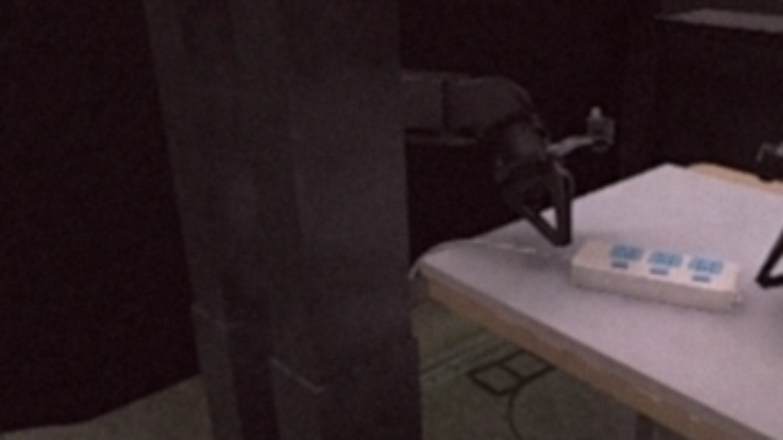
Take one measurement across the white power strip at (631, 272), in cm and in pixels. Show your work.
Actual size ≈ 18.4 cm
Endpoints: (563, 261), (735, 289)
Apparent size = √((735 − 563)² + (289 − 261)²) = 174 px
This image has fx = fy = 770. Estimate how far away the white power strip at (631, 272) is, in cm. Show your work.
Distance = focal length × actual size / apparent size = 770 × 18.4 / 174 = 81.4 cm
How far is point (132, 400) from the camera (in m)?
1.501
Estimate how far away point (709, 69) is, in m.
2.124
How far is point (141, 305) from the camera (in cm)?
145.6
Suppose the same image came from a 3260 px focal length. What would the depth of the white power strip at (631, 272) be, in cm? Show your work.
Distance = focal length × actual size / apparent size = 3260 × 18.4 / 174 = 344.7 cm
